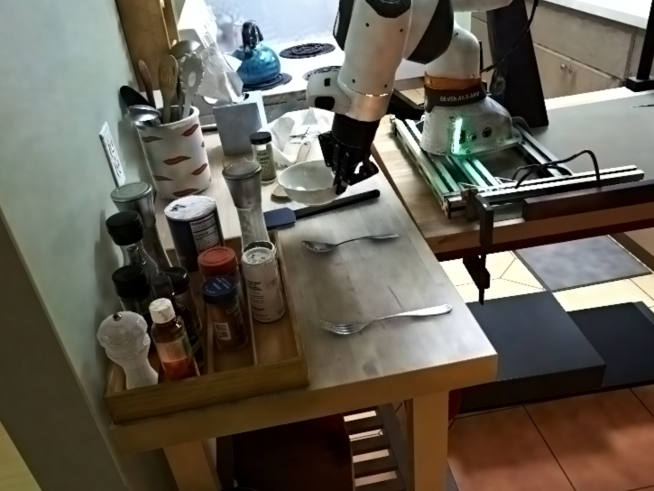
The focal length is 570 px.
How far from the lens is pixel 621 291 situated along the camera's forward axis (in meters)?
2.335

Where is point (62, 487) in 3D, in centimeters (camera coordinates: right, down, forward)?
(-35.9, 33.0, 75.0)

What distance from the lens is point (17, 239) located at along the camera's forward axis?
0.576 meters

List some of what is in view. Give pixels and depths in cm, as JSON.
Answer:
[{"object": "jar", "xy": [222, 324], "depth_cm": 79.9}, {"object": "white grinder", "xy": [122, 334], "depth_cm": 68.4}, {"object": "salt grinder", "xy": [251, 218], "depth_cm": 95.2}, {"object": "white bowl", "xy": [309, 180], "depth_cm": 114.9}, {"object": "utensil container", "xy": [182, 175], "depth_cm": 129.4}]

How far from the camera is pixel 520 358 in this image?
5.723ft

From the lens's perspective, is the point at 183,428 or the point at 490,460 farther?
the point at 490,460

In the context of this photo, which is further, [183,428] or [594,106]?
[594,106]

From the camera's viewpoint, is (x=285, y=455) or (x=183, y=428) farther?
(x=285, y=455)

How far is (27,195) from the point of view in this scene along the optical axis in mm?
622

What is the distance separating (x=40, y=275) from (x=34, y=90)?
24.5cm

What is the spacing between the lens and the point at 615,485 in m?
1.595

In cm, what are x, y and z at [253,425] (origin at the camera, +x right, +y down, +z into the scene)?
(-10.1, 25.0, 77.5)

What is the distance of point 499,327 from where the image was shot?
6.158 feet

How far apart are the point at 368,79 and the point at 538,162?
0.540 metres

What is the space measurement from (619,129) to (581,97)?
25.0cm

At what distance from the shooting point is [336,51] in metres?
2.369

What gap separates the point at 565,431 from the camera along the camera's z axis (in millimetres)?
1768

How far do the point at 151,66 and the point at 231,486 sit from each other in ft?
3.311
